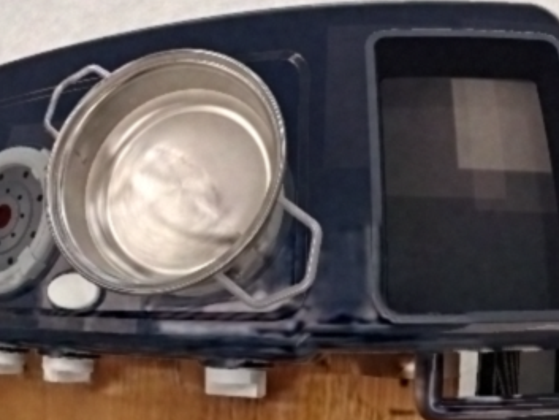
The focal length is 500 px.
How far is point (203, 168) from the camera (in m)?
0.21
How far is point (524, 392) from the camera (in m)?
0.55
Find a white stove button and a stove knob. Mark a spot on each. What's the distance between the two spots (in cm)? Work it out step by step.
White stove button: at (68, 292), depth ≈ 21.8 cm
Stove knob: at (214, 384), depth ≈ 22.0 cm
Offset across the image ≈ 8.1 cm
Depth offset = 22.0 - 21.8 = 0.2 cm
Straight-line distance = √(offset across the image² + depth offset²) = √(8.1² + 0.2²) = 8.1 cm
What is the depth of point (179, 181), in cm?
20.7
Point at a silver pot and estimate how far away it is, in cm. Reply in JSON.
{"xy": [151, 145], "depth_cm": 21.4}
